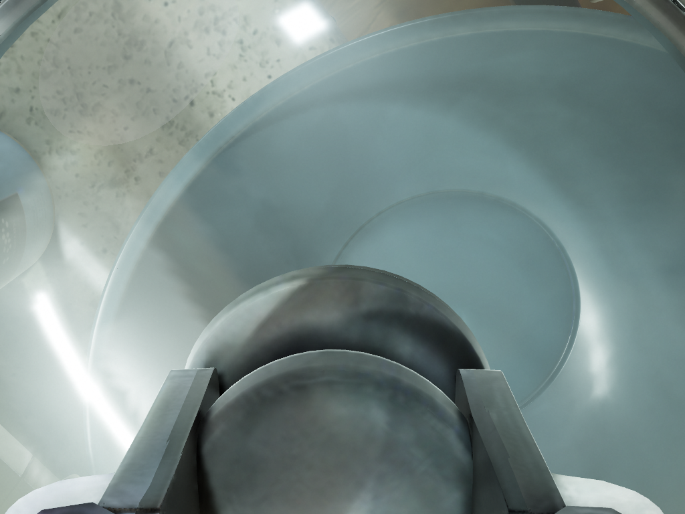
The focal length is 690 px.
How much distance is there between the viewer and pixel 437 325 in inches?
4.43

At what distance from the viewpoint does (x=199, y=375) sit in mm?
105

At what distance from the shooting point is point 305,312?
11.0cm

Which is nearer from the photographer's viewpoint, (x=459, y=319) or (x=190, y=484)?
(x=190, y=484)

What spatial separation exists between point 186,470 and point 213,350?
2.8 centimetres

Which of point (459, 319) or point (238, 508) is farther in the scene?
point (459, 319)

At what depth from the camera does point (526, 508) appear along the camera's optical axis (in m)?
0.075

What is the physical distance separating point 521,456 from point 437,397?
1.4cm

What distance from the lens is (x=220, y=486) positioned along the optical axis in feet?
0.309

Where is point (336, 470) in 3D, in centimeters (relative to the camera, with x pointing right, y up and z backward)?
(-0.1, -2.9, -9.3)

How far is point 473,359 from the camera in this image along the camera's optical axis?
114mm

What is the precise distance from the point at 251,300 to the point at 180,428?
0.091ft

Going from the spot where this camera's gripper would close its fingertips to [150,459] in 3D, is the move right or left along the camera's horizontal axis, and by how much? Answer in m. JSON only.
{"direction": "left", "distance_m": 0.022}

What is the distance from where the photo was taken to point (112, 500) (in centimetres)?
7.6

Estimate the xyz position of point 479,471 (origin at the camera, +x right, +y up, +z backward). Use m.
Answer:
(0.018, -0.028, -0.089)

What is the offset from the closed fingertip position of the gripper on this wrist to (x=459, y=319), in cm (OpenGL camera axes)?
(2.1, 1.6, -0.3)

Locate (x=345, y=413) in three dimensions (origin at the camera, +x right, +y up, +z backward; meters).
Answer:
(0.000, -0.021, -0.091)

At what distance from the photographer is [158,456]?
0.085m

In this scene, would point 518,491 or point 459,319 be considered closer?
point 518,491

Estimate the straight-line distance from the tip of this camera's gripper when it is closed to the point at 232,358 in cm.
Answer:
2.0

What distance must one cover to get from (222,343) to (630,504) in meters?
0.064

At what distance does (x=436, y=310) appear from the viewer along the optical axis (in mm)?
113
